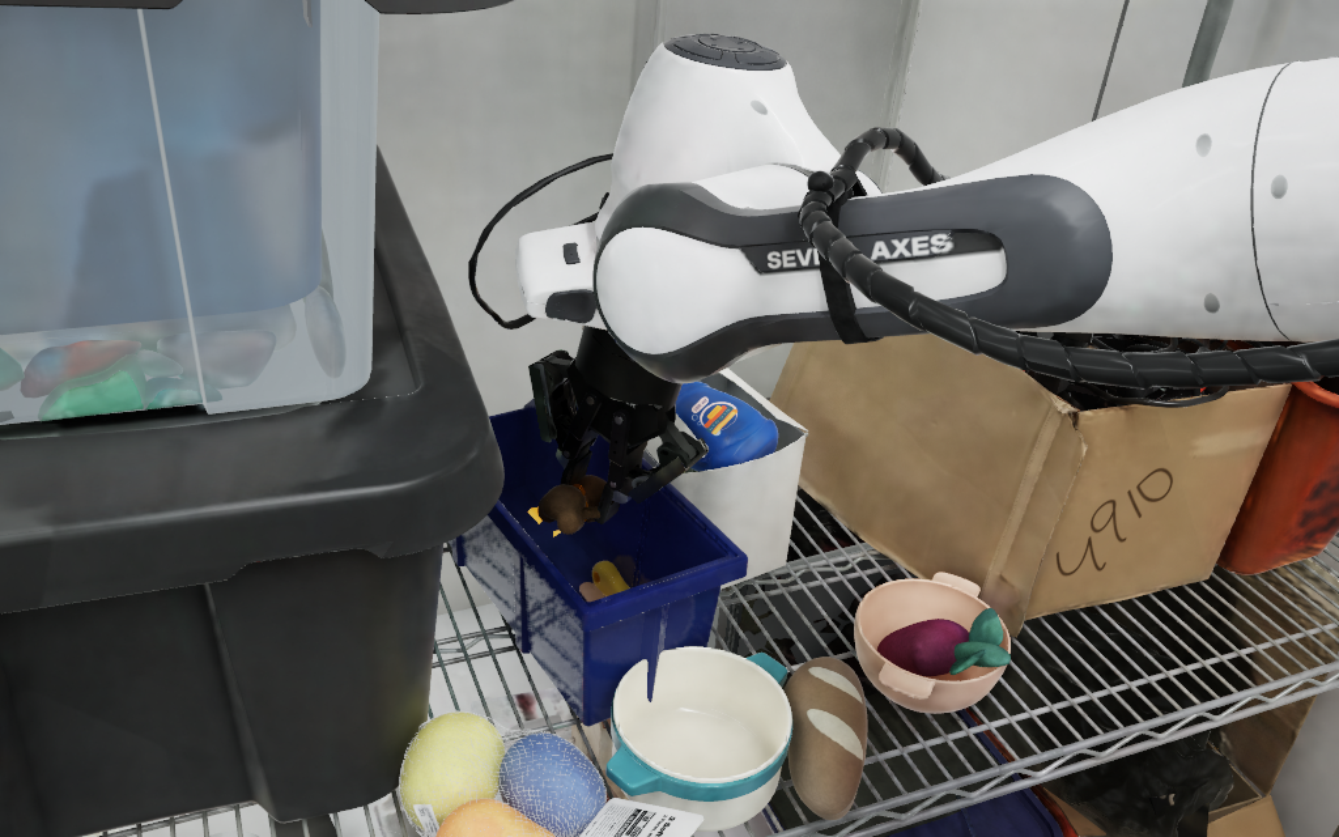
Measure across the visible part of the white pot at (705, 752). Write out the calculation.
Physical size ≈ 11.9 cm
Opposite edges: (610, 731), (788, 746)
Size in the image = √((788 − 610)² + (746 − 731)²) = 179 px
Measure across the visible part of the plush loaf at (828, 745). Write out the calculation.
Physical size ≈ 12.1 cm
Opposite edges: (822, 656), (833, 819)
Size in the image = √((833 − 822)² + (819 − 656)²) = 163 px
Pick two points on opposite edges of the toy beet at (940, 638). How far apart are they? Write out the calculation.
Physical size ≈ 4.3 cm
Opposite edges: (937, 618), (947, 673)
Size in the image = √((947 − 937)² + (673 − 618)²) = 56 px
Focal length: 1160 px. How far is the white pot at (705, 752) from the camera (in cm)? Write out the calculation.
Depth = focal length × physical size / size in the image = 1160 × 11.9 / 179 = 77.1 cm
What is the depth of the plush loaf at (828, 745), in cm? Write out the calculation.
Depth = focal length × physical size / size in the image = 1160 × 12.1 / 163 = 86.1 cm
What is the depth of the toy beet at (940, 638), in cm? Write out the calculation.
Depth = focal length × physical size / size in the image = 1160 × 4.3 / 56 = 89.1 cm
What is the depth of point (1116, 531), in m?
0.97
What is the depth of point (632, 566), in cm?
95.1
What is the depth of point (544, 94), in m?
1.62
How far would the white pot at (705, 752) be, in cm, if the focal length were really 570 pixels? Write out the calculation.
Depth = focal length × physical size / size in the image = 570 × 11.9 / 179 = 37.9 cm
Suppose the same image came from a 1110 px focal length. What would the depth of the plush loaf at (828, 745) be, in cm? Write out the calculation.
Depth = focal length × physical size / size in the image = 1110 × 12.1 / 163 = 82.4 cm
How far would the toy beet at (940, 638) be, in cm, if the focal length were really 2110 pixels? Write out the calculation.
Depth = focal length × physical size / size in the image = 2110 × 4.3 / 56 = 162.0 cm
